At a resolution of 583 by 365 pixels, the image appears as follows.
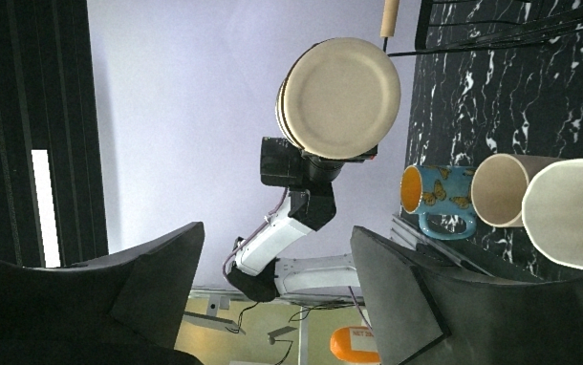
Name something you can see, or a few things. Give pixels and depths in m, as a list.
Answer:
- black wire dish rack [424, 15]: 0.381 m
- blue cup [426, 199]: 0.443 m

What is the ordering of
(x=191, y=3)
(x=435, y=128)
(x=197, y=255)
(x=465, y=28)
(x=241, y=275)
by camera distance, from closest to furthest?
(x=197, y=255) → (x=241, y=275) → (x=465, y=28) → (x=435, y=128) → (x=191, y=3)

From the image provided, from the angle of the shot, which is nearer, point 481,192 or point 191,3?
point 481,192

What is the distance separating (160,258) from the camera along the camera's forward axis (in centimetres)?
9.4

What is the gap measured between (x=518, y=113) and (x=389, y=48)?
476 millimetres

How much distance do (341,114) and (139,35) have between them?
90.1cm

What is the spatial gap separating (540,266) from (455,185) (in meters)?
0.143

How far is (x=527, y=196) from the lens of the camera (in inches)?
10.12

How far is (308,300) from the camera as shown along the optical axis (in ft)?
2.866

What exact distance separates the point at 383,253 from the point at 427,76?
2.318 ft

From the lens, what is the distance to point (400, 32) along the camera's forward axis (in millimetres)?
787

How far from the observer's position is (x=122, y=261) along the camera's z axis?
0.246 feet

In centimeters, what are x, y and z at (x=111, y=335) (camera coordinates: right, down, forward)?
(-5.2, 4.4, 6.8)

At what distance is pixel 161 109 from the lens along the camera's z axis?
0.805 meters

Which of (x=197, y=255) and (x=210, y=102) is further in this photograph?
(x=210, y=102)

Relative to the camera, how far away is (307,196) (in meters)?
0.404

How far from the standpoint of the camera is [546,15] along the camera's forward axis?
15.03 inches

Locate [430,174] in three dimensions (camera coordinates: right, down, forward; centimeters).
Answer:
(22.5, -1.1, 45.0)
